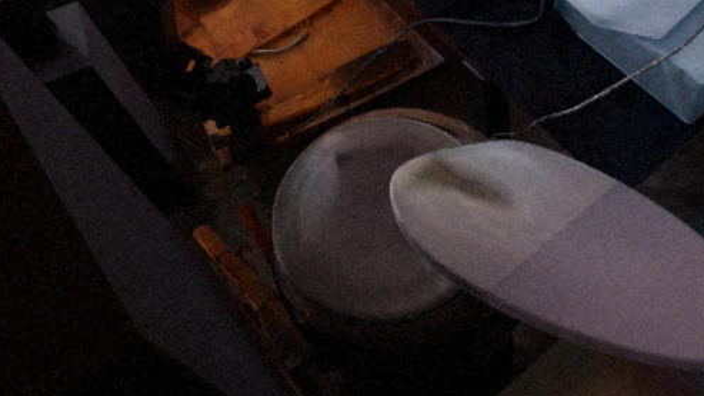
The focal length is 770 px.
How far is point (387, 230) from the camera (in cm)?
94.9
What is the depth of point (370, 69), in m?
1.351
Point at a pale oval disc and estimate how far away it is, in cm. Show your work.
Location: (621, 256)
Edge pixels: (540, 330), (615, 179)
Size in pixels = √((615 − 540)² + (330 − 179)²) = 169 px
Physical size ≈ 19.1 cm
Depth = focal length × physical size / size in pixels = 770 × 19.1 / 169 = 87.0 cm
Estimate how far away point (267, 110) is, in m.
1.358
